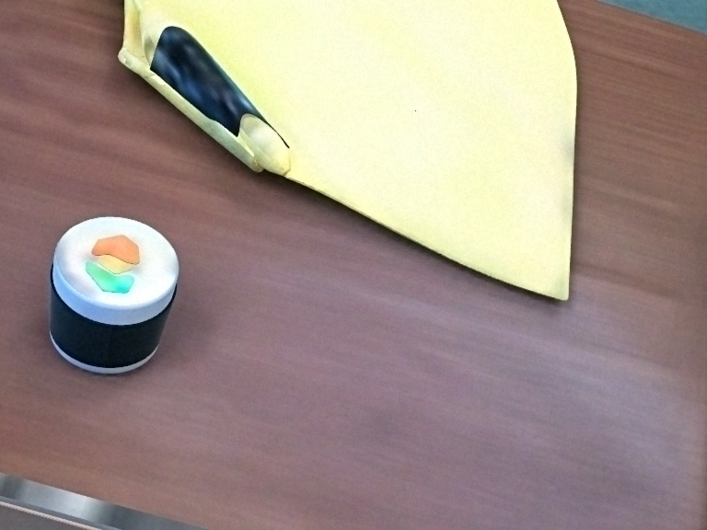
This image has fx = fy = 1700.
the sushi roll at (92, 271) distance to camera = 417 millimeters
farther from viewpoint the spot at (263, 262) vs the spot at (699, 10) = The spot at (699, 10)
sensor-to-spot at (52, 185) distance = 477 millimeters
depth reading for the spot at (378, 432) = 441 millimeters
farthest of the spot at (97, 354) and the spot at (317, 213) = The spot at (317, 213)
straight-line distance the spot at (378, 432) to the sushi roll at (92, 271) = 85 millimeters
viewer distance to the spot at (686, 436) = 464 millimeters
